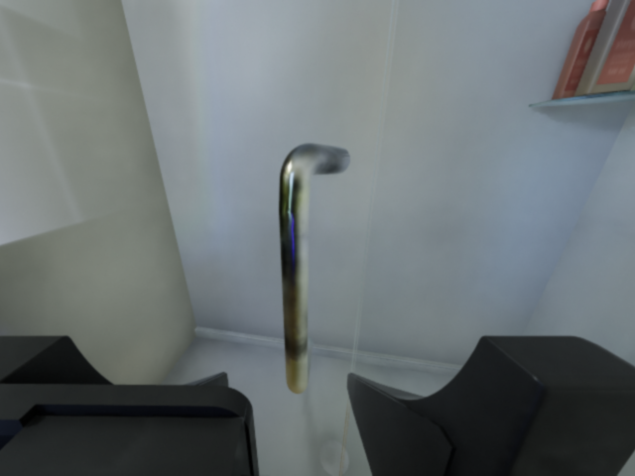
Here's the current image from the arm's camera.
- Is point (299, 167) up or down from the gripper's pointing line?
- Up.
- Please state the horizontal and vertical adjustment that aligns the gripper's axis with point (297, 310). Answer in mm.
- 6 millimetres right, 27 millimetres up.
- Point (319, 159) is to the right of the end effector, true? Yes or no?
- yes
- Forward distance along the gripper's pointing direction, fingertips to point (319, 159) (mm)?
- 36 millimetres forward.
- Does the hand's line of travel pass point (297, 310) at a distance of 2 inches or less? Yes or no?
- yes
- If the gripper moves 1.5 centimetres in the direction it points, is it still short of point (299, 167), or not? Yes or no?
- yes
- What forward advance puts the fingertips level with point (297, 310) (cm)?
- Approximately 3.1 centimetres.
